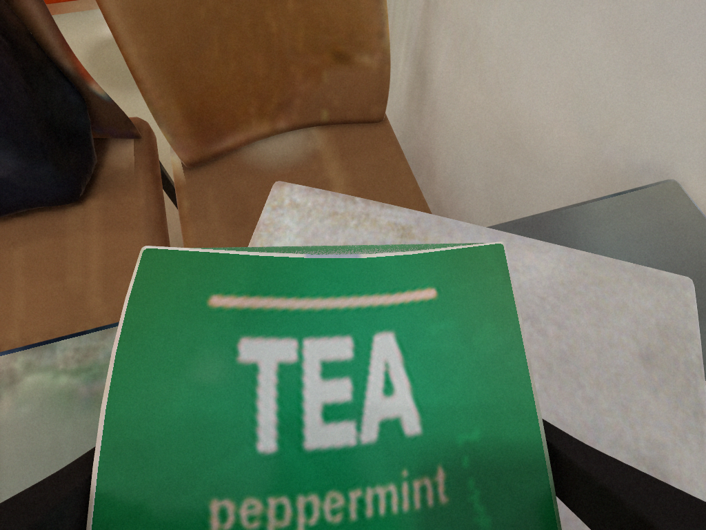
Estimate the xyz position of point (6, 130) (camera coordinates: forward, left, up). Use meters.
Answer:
(0.493, 0.465, 0.180)

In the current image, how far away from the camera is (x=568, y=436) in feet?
0.248

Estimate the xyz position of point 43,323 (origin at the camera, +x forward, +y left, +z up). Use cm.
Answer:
(54.7, 46.0, -8.7)

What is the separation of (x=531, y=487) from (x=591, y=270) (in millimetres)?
158

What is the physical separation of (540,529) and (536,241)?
159mm

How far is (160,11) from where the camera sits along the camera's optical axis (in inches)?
19.97

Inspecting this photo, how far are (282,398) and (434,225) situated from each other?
0.149 meters

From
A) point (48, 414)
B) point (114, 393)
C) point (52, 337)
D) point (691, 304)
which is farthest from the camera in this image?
point (52, 337)

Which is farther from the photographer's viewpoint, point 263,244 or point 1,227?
point 1,227

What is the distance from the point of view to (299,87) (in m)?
0.662

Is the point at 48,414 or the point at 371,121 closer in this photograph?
the point at 48,414

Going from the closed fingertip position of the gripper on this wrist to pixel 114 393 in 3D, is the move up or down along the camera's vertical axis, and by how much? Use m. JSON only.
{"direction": "up", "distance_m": 0.018}

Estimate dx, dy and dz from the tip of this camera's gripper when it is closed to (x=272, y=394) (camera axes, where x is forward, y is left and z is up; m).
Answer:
(-0.035, 0.009, 0.017)

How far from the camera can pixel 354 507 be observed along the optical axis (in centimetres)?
6.5

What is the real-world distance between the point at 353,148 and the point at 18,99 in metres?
0.496

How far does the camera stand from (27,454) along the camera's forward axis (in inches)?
8.56

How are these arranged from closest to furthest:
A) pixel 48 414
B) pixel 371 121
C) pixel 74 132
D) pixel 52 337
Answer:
pixel 48 414, pixel 52 337, pixel 74 132, pixel 371 121

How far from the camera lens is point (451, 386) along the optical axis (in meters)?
0.073

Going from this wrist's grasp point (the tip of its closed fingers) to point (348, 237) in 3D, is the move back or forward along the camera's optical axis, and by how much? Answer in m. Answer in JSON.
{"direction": "forward", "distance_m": 0.090}

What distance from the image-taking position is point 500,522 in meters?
0.064

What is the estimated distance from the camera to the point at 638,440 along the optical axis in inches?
6.22

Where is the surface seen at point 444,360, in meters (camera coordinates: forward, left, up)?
(0.075, -0.019, -0.019)

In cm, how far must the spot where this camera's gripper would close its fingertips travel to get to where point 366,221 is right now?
11.5

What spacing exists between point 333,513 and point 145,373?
1.68 inches

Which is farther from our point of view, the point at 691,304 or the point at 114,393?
the point at 691,304

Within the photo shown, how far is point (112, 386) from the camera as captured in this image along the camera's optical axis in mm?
68

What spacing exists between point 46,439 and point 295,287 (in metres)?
0.244
